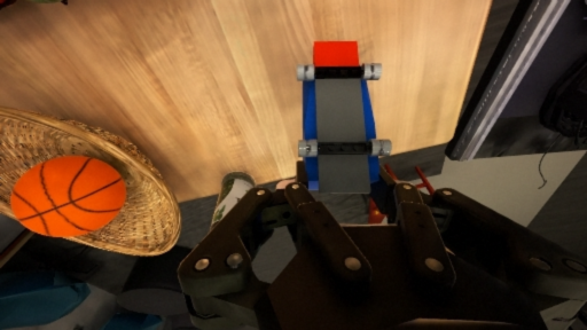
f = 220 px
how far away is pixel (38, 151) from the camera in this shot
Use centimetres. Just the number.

24.5

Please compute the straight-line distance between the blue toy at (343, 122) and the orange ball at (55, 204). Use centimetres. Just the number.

27.3

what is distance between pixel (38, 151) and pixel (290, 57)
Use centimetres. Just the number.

30.2

